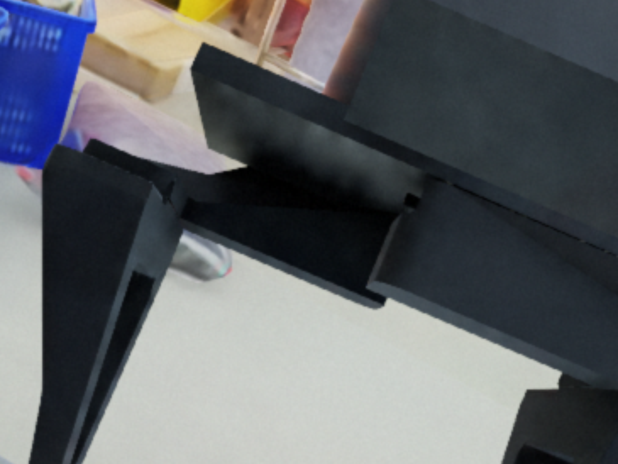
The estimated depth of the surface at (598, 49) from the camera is 101 millimeters.
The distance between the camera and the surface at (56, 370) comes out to 172 millimeters.
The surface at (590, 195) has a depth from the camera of 115 millimeters.
